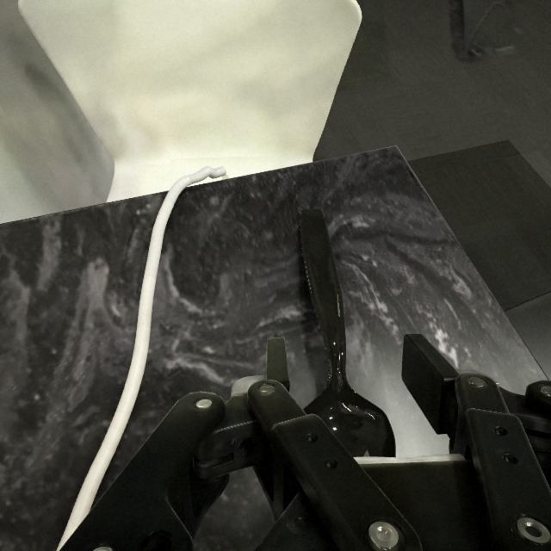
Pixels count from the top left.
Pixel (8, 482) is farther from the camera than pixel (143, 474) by 5 inches.
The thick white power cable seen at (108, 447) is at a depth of 8 inches.
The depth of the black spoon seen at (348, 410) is 10 inches.
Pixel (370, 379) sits 10 inches from the camera.
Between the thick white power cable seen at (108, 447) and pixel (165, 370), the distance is 2 inches.
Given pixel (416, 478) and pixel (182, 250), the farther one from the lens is pixel (182, 250).
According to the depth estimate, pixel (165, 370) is 10 inches from the camera.
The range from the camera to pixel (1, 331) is 10 inches.
